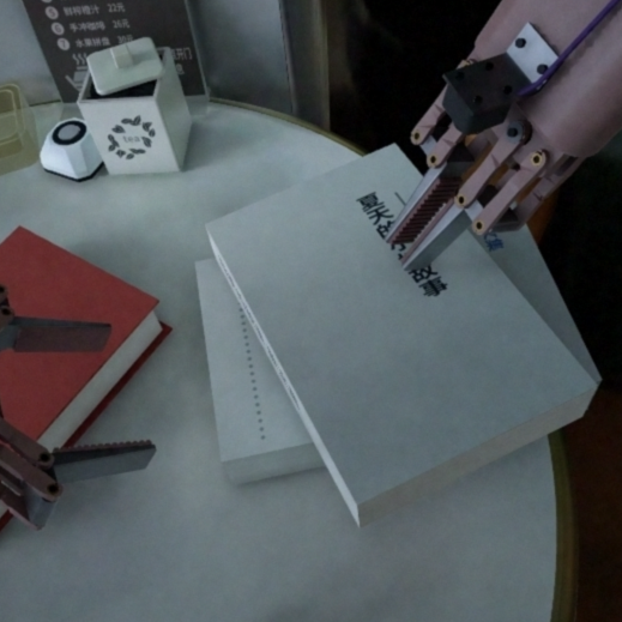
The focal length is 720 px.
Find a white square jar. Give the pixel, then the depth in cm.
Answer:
(119, 134), 62.7 cm

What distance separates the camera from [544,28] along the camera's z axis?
336 mm

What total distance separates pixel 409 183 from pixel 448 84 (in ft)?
0.577

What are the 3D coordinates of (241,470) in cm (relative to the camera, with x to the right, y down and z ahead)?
(-4.6, 10.5, 46.8)

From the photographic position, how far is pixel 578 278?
0.800 meters

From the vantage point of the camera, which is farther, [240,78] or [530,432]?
[240,78]

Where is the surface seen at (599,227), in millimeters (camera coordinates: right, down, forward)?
(303, -88, 769)

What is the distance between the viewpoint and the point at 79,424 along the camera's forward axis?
0.519m

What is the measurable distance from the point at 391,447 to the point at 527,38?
21.9 centimetres

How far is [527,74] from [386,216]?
0.172 meters

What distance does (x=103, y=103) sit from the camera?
600 millimetres

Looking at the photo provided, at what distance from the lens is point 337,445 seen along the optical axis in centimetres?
40.7

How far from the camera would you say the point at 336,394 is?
0.425 metres

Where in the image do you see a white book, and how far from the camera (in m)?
[273,422], 0.463 m

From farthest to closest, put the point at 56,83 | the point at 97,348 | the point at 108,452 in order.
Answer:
the point at 56,83
the point at 97,348
the point at 108,452

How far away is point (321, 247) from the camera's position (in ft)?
1.610

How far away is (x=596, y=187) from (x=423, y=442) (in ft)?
1.515

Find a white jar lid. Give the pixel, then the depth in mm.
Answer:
(109, 68), 614 mm

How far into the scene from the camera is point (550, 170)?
0.356 metres
